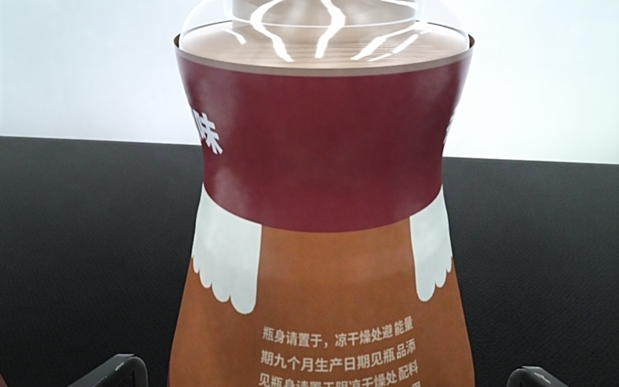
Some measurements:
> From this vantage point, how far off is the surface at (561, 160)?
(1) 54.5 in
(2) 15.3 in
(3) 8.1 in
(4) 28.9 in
2
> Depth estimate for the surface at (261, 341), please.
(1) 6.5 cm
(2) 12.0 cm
1
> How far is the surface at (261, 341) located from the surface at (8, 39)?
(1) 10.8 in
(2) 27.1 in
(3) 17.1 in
3
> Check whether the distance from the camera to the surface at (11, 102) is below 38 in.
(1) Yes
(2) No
1
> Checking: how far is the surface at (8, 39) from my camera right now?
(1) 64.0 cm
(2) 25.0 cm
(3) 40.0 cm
3
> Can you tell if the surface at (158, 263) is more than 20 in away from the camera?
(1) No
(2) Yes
1
